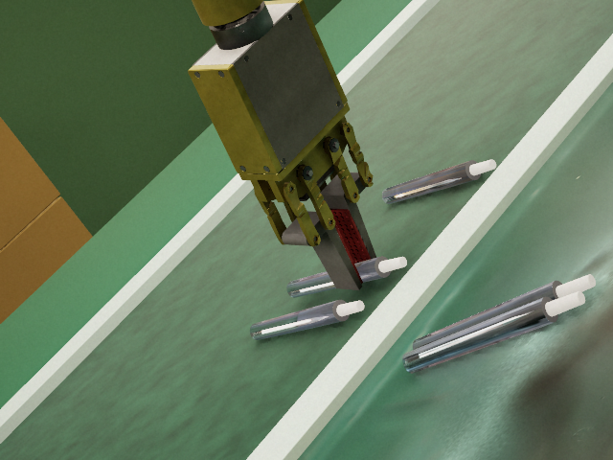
<question>Distance from camera to the clear tube seen at column 380, row 269: does it exceed 1.9 ft? True or false?</question>
<answer>true</answer>
<question>Distance from camera to pixel column 388, row 219: does it exceed 7 ft? True or false?</question>
<answer>false</answer>
<question>Distance from camera to pixel column 451, row 102: does it exceed 2 ft? True or false?</question>
<answer>true</answer>
<question>Distance from camera to pixel column 393, row 203: does it exceed 8 ft? True or false?</question>
<answer>false</answer>
<question>Distance from camera to pixel column 463, row 61: does it exceed 3 ft? True or false?</question>
<answer>true</answer>
